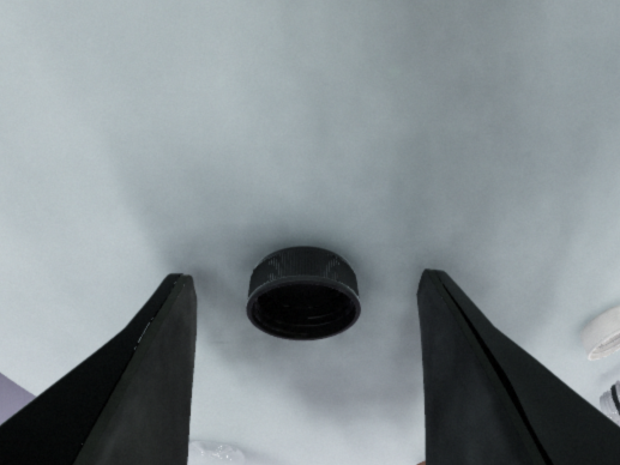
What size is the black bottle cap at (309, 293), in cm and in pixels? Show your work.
Real span ≈ 2.8 cm
Endpoints: (248, 293), (358, 293)
Span in pixels = 358 - 248 = 110 px
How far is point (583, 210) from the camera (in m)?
0.09
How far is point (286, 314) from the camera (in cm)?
11.1
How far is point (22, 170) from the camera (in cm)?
8.3
